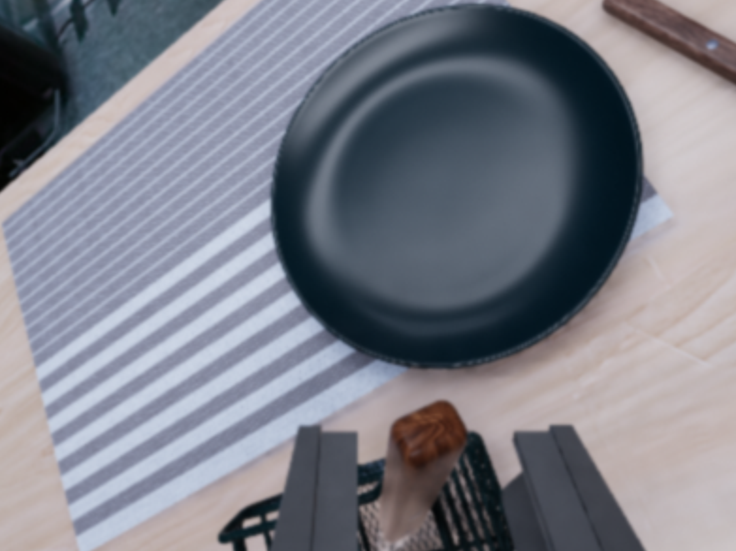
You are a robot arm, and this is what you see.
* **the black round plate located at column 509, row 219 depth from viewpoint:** 292 millimeters.
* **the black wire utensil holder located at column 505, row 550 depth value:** 221 millimeters.
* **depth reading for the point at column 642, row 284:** 272 millimeters.
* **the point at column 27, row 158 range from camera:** 1459 millimeters.
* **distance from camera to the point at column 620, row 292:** 276 millimeters.
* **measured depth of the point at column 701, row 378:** 257 millimeters.
